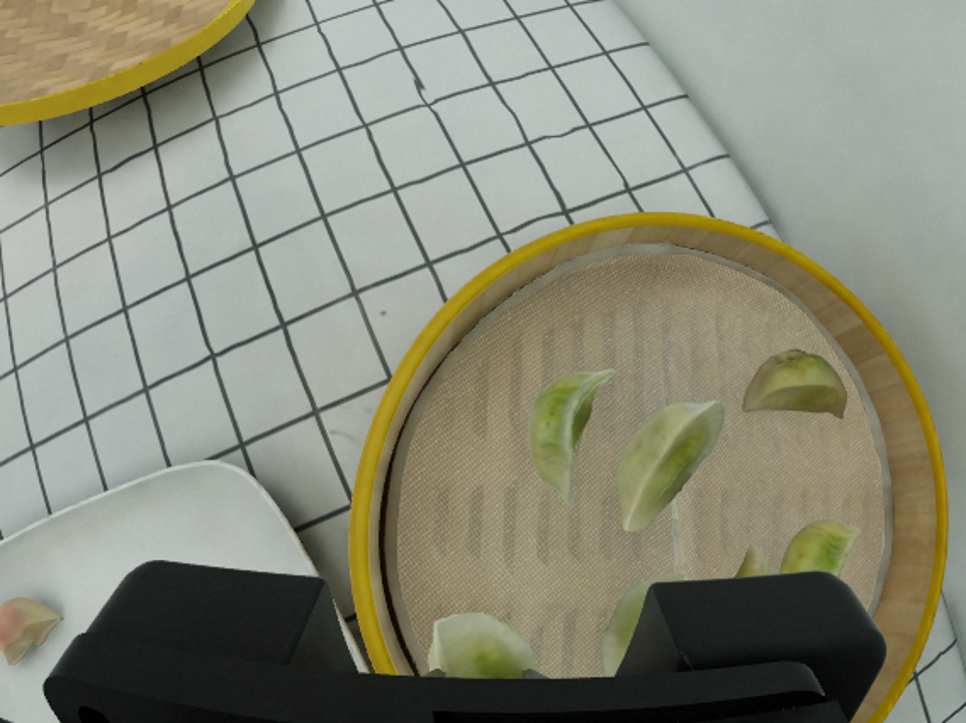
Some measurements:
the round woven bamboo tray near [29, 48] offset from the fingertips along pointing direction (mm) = 231
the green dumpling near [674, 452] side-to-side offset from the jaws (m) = 0.076 to the right
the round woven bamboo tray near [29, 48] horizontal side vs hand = left
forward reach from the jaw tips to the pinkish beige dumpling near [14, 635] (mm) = 46
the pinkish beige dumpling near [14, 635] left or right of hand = left
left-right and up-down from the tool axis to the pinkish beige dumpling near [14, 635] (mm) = 230 to the left, 67 down
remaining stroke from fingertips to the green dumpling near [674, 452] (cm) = 10.4
